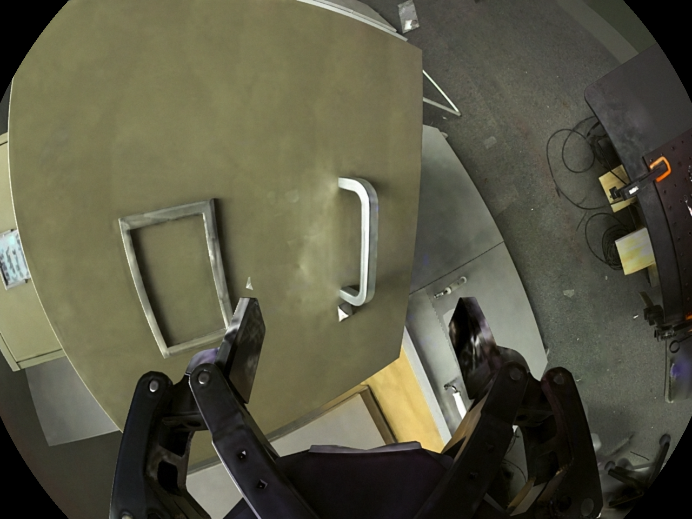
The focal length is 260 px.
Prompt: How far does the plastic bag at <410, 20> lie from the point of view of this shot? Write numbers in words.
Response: one hundred four centimetres

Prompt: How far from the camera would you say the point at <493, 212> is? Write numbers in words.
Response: one hundred nine centimetres

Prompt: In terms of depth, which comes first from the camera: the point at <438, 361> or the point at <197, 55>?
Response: the point at <197, 55>

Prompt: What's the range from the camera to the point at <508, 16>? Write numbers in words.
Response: sixty-six centimetres

